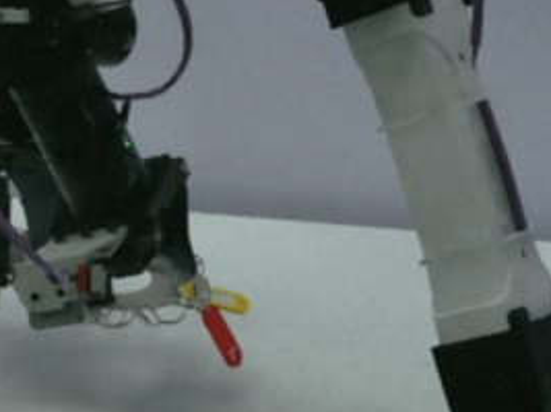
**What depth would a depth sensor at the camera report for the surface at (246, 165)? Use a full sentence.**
The photo places the surface at (246, 165) at a depth of 2.03 meters.

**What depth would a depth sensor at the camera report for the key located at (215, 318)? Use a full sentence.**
The photo places the key located at (215, 318) at a depth of 1.51 meters.

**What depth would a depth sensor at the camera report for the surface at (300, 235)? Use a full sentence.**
The photo places the surface at (300, 235) at a depth of 1.96 meters.

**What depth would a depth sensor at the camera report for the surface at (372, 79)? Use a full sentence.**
The photo places the surface at (372, 79) at a depth of 1.21 meters.

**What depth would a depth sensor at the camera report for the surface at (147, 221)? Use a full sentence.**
The photo places the surface at (147, 221) at a depth of 1.37 meters.

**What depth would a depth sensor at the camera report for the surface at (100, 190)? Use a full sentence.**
The photo places the surface at (100, 190) at a depth of 1.38 meters.

